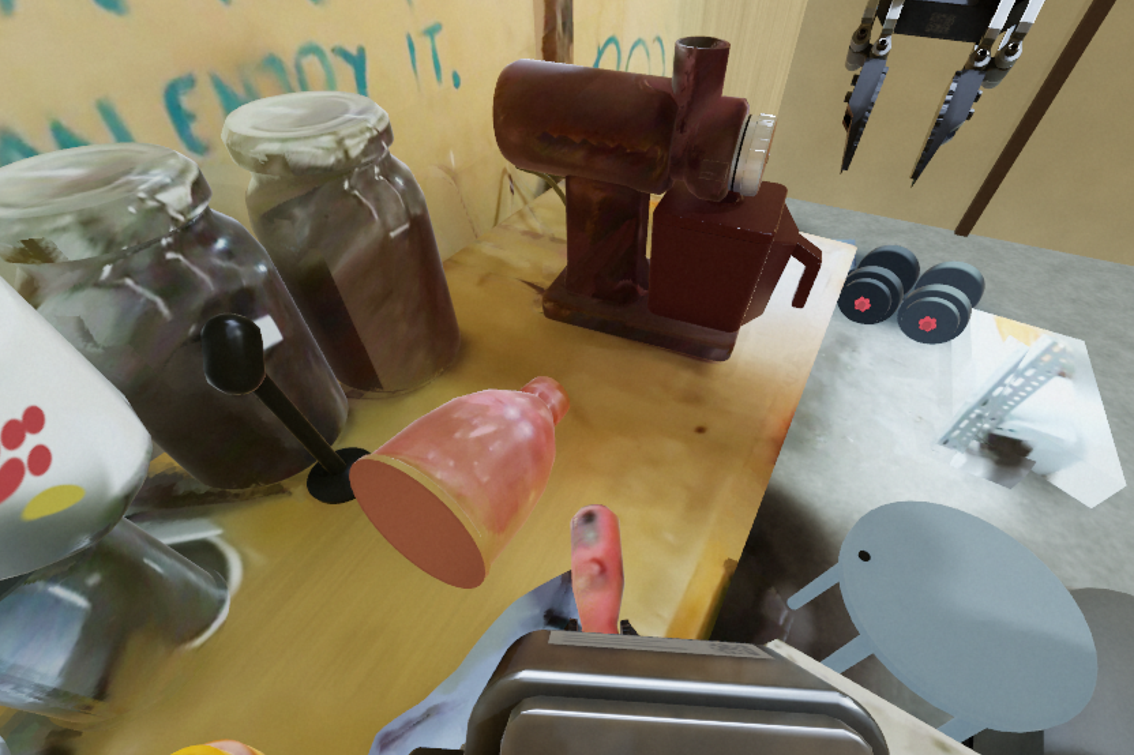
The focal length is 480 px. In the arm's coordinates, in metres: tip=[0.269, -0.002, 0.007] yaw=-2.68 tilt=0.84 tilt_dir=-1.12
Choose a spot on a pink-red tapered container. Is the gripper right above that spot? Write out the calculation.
Pink-red tapered container: at (462, 518)
Going straight down, the gripper lands at: (595, 677)
Offset right in the image ≈ -0.070 m
Offset up in the image ≈ 0.062 m
Image right, in the arm's axes = (cos(yaw), sin(yaw)) = (cos(-2.68), sin(-2.68)) = (-0.895, -0.445)
Image up, in the arm's axes = (-sin(yaw), cos(yaw)) = (0.445, -0.895)
Move = offset right * image right + offset up * image up = -0.070 * (-0.895, -0.445) + 0.062 * (0.445, -0.895) = (0.090, -0.024) m
Target = tip + move = (0.269, -0.002) + (0.090, -0.024) = (0.359, -0.026) m
Length of the move = sqrt(0.090^2 + (-0.024)^2) = 0.093 m
Lined up (within 0.02 m)? 0.093 >= 0.02, so no
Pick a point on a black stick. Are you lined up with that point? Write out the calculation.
Black stick: at (246, 368)
Going straight down, the gripper lands at: (595, 677)
Offset right in the image ≈ -0.191 m
Offset up in the image ≈ 0.128 m
Image right, in the arm's axes = (cos(yaw), sin(yaw)) = (cos(-2.68), sin(-2.68)) = (-0.895, -0.445)
Image up, in the arm's axes = (-sin(yaw), cos(yaw)) = (0.445, -0.895)
Move = offset right * image right + offset up * image up = -0.191 * (-0.895, -0.445) + 0.128 * (0.445, -0.895) = (0.228, -0.030) m
Target = tip + move = (0.269, -0.002) + (0.228, -0.030) = (0.497, -0.032) m
Length of the move = sqrt(0.228^2 + (-0.030)^2) = 0.230 m
Lined up (within 0.02 m)? 0.230 >= 0.02, so no
